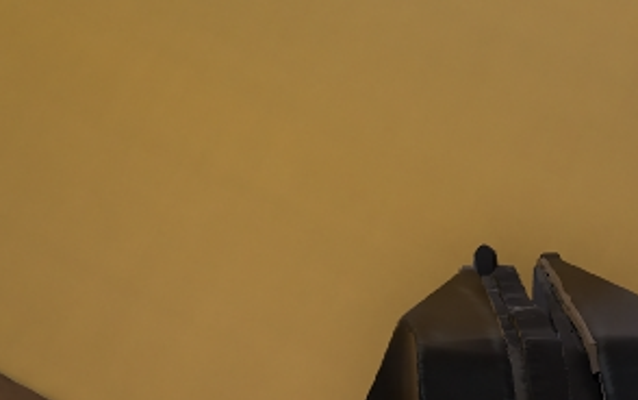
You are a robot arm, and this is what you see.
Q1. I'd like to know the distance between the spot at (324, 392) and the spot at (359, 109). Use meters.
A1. 0.030

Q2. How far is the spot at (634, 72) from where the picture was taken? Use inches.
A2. 4.6

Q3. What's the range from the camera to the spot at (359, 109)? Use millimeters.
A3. 117

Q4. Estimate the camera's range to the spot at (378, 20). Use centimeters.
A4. 12.0

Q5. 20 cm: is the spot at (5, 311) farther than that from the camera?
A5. nope

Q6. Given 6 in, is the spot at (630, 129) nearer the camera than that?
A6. yep

